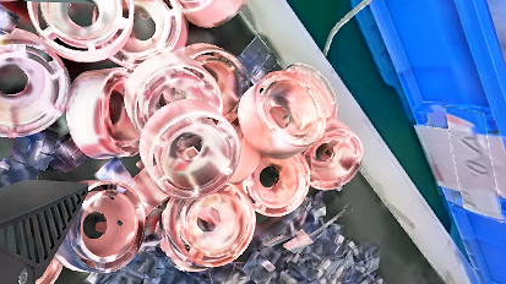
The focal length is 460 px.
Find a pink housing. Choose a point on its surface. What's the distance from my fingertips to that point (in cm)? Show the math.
Where the fingertips would meet: at (67, 93), depth ≈ 19.9 cm
Pink housing: at (190, 180), depth ≈ 28.0 cm
Ahead = object depth − fingertip depth = 28.0 − 19.9 = 8.1 cm
Right of the fingertips ≈ 4.2 cm
Down from the fingertips ≈ 4.6 cm
Straight-line distance = √(ahead² + right² + down²) = √(8.1² + 4.2² + 4.6²) = 10.2 cm
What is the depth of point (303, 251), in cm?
38.7
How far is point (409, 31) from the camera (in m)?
0.416
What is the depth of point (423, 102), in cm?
45.9
